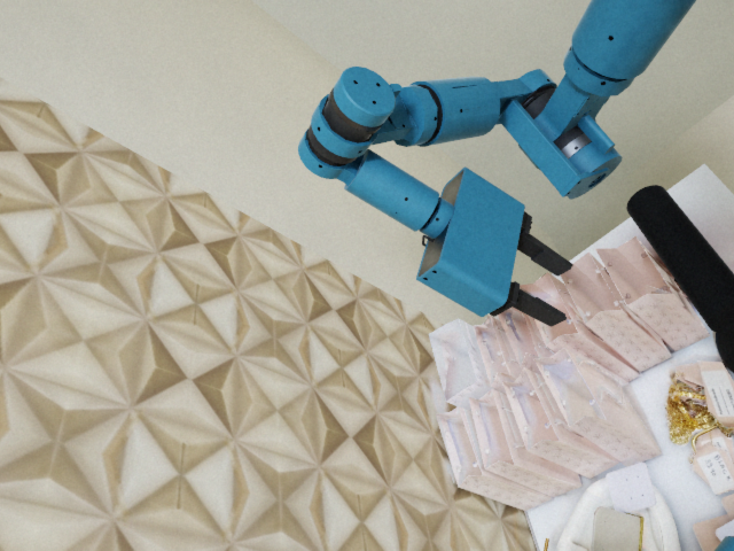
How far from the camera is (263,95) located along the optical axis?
1110 millimetres

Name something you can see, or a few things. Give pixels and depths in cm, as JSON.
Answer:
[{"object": "pink paper gift bag", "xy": [606, 427], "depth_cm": 69.5}, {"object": "black stand", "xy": [687, 256], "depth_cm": 55.9}]

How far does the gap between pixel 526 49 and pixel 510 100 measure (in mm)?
983

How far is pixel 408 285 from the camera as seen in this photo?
105.1 centimetres

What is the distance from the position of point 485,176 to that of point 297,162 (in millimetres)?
948

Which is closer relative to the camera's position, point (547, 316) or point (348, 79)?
point (348, 79)

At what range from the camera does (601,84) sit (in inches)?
24.15

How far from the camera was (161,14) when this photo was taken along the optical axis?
1.02 m

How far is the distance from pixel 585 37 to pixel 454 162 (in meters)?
1.20

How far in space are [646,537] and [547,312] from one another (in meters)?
0.31

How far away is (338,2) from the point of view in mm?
1426

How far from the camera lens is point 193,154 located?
2.708ft

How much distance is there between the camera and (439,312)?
1.07 metres

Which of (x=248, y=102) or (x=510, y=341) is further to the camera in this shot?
(x=248, y=102)

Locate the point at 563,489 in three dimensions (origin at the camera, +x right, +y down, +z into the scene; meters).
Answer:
(0.264, 0.288, 0.815)

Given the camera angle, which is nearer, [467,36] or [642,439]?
[642,439]

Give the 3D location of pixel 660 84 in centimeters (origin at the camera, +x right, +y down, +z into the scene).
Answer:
(82.2, -53.6, 170.6)

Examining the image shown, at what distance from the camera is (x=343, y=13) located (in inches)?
56.87
